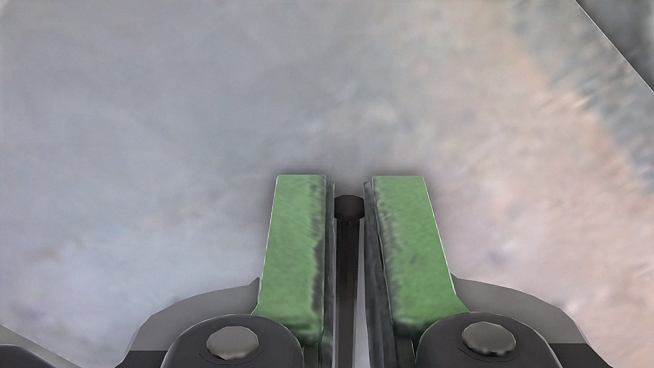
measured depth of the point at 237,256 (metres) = 0.115
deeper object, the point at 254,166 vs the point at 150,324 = point at 254,166
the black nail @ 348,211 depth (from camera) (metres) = 0.095
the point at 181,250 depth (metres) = 0.113
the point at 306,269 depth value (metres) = 0.073
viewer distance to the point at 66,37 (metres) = 0.092
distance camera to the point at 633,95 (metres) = 0.100
